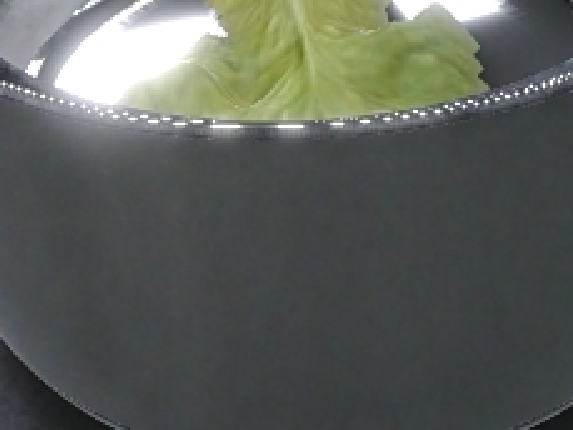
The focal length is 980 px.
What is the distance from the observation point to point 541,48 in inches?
13.30

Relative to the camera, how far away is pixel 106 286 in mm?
225

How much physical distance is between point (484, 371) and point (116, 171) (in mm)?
100

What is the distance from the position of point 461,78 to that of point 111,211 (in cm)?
15.0

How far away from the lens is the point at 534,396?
0.253 meters

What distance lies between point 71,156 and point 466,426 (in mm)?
121

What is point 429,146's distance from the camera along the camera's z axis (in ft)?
0.625

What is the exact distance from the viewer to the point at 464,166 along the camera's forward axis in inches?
7.69

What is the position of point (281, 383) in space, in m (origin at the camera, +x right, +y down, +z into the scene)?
(-0.001, 0.039, 0.232)

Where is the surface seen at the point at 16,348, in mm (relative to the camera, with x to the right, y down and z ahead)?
(-78, 39, 278)

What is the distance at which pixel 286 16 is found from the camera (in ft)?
1.091

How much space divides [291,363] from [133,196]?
56 mm

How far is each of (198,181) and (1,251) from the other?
73 millimetres

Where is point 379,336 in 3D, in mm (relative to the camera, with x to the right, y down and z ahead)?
(20, 27, 222)

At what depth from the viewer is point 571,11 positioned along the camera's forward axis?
0.346 metres

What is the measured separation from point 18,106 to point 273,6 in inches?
6.06

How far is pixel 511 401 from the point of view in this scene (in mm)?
250

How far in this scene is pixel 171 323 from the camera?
0.739 ft
